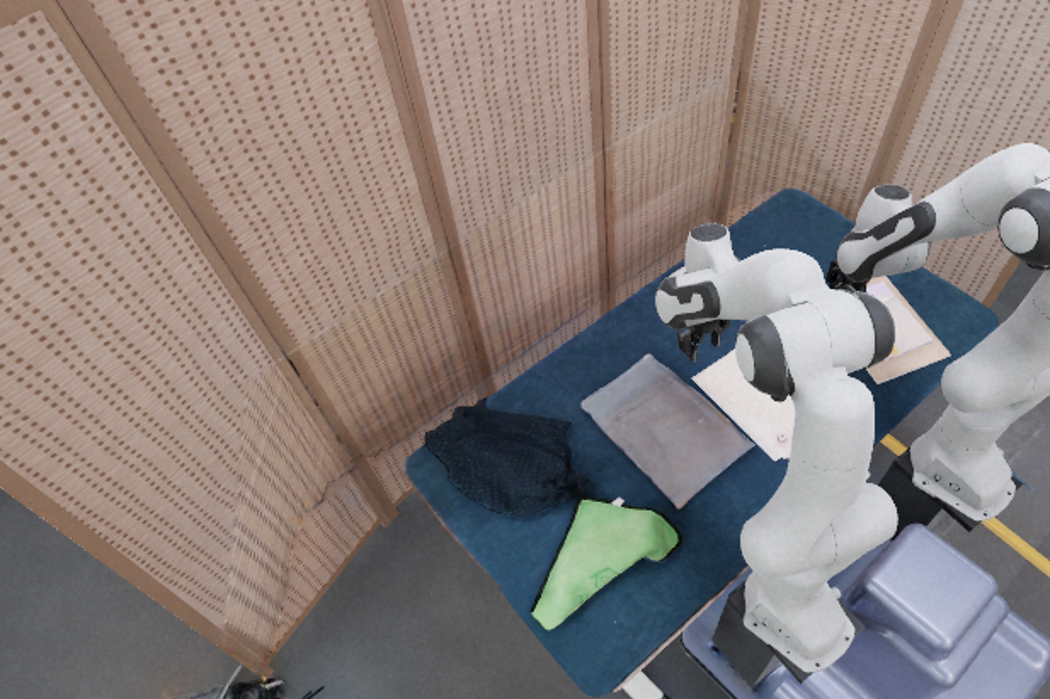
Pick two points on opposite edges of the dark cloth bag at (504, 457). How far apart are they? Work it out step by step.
True span ≈ 27.8 cm
Opposite edges: (447, 475), (566, 438)
Span in the image = √((566 − 447)² + (475 − 438)²) = 125 px
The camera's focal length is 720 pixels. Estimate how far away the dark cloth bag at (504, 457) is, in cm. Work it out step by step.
Distance = focal length × true span ÷ span in the image = 720 × 27.8 ÷ 125 = 160.1 cm
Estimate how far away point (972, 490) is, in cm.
148.8
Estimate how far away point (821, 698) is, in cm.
169.4
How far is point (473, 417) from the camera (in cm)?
167.4
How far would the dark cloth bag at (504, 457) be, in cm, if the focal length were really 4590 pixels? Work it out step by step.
Distance = focal length × true span ÷ span in the image = 4590 × 27.8 ÷ 125 = 1020.8 cm
